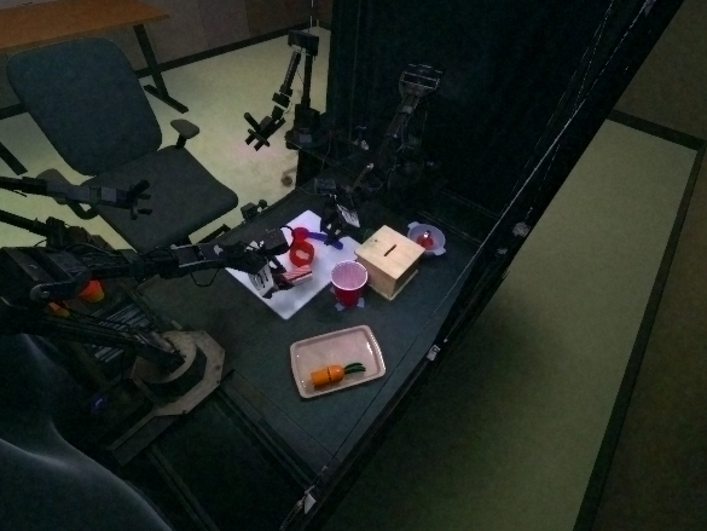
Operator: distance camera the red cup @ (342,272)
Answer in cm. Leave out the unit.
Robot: 94.9
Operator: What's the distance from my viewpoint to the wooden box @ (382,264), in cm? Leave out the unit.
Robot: 92.5
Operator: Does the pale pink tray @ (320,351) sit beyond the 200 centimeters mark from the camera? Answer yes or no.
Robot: no
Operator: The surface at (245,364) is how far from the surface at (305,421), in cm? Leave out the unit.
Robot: 20.8
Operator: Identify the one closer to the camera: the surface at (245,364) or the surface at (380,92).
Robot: surface at (245,364)
